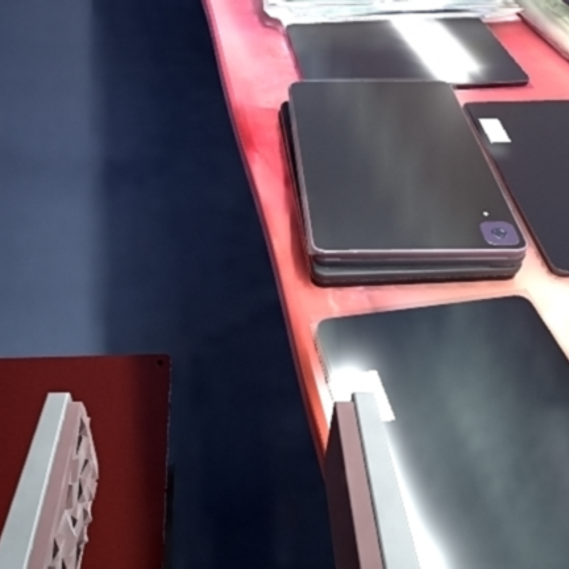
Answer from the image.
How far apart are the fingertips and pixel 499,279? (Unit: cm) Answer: 43.2
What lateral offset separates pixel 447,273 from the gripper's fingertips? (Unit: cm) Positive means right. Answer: +16.5
